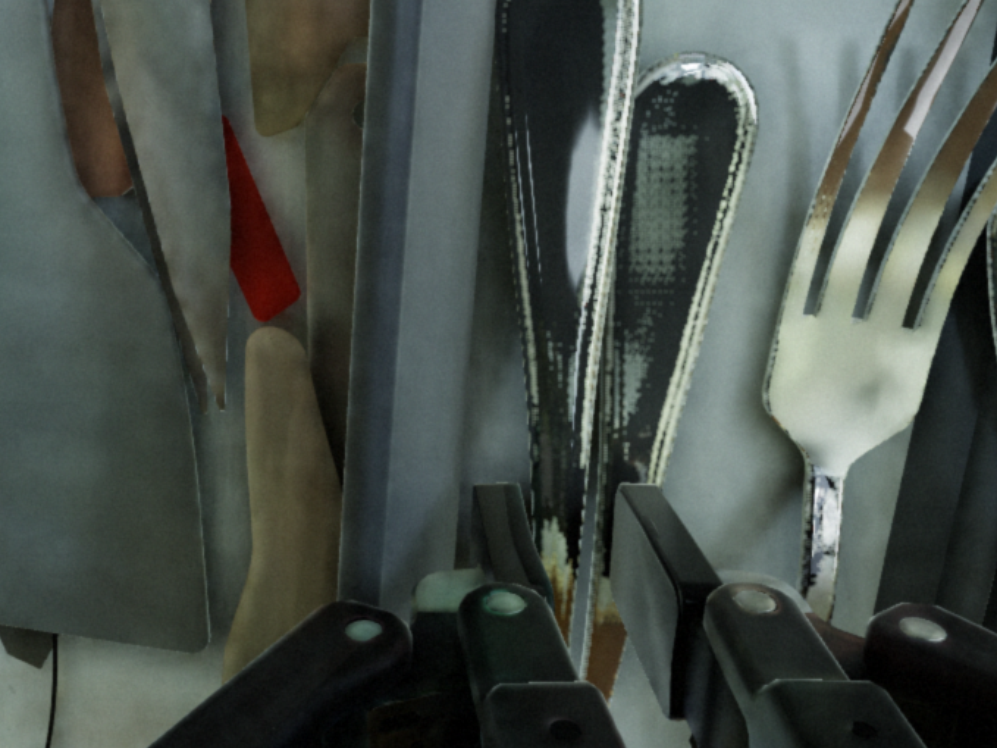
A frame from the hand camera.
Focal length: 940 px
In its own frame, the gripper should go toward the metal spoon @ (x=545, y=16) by 0 cm left and 9 cm up.
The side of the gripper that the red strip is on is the left.
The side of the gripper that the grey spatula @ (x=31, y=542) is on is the left.
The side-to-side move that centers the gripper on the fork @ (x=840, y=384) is 5 cm right.
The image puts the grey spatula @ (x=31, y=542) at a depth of 18 cm.
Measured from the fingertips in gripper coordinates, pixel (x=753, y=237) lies 3 cm right, 5 cm up and 1 cm forward.
